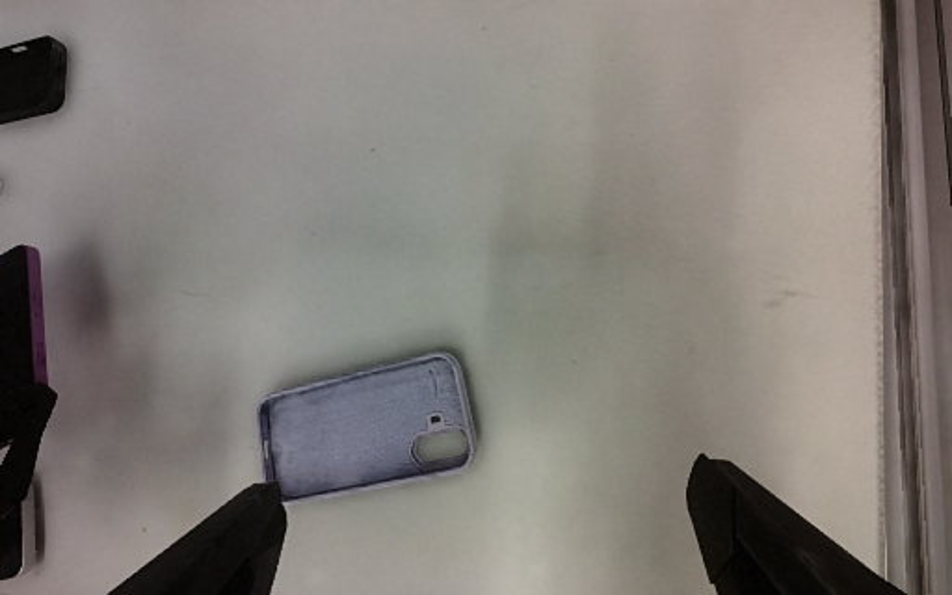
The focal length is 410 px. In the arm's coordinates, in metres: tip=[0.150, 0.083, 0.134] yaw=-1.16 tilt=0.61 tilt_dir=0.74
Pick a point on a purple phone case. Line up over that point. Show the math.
Purple phone case: pixel (346, 441)
Spot straight below the gripper: (539, 411)
Gap right in the picture ≈ -0.131 m
Gap up in the picture ≈ -0.024 m
Picture right, in the arm's axes = (cos(yaw), sin(yaw)) = (cos(-1.16), sin(-1.16)) = (0.399, -0.917)
Picture up, in the arm's axes = (-sin(yaw), cos(yaw)) = (0.917, 0.399)
Move = gap right × picture right + gap up × picture up = -0.131 × (0.399, -0.917) + (-0.024) × (0.917, 0.399) = (-0.074, 0.111) m
Target = tip + move = (0.150, 0.083) + (-0.074, 0.111) = (0.076, 0.194) m
Length of the move = √((-0.074)² + 0.111²) = 0.133 m
Lined up before the move (within 0.02 m)? 0.133 ≥ 0.02, so no
